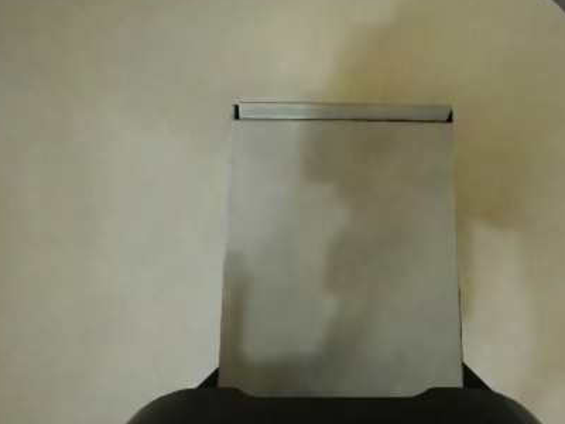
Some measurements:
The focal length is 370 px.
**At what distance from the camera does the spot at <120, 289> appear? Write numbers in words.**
twenty-six centimetres

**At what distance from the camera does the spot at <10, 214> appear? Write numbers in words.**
twenty-eight centimetres

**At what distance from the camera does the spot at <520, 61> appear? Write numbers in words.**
twenty-three centimetres

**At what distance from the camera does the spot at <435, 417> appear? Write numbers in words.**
three centimetres

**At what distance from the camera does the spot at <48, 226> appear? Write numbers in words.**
twenty-seven centimetres

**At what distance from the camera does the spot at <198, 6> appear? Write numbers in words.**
twenty-seven centimetres

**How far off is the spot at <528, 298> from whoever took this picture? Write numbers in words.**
twenty-one centimetres

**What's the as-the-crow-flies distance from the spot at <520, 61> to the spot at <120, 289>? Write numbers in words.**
thirty centimetres

